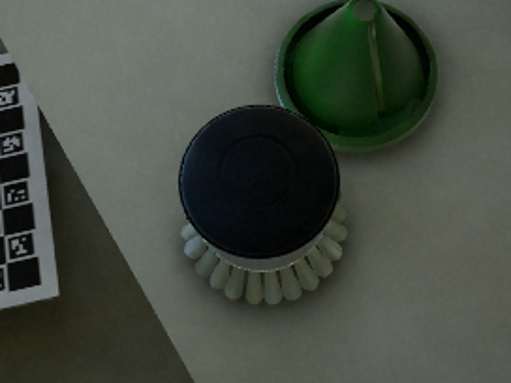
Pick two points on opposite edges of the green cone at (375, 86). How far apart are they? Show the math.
Actual size ≈ 7.0 cm
Endpoints: (297, 20), (419, 123)
Size in pixels = sqrt((419 - 297)^2 + (123 - 20)^2) = 160 px
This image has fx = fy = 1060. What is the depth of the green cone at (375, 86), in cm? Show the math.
Distance from the camera = focal length * actual size / size in pixels = 1060 * 7.0 / 160 = 46.4 cm
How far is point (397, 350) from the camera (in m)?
0.43
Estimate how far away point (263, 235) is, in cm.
37.0
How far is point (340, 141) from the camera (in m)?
0.45
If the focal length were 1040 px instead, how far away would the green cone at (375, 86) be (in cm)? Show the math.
Distance from the camera = focal length * actual size / size in pixels = 1040 * 7.0 / 160 = 45.5 cm
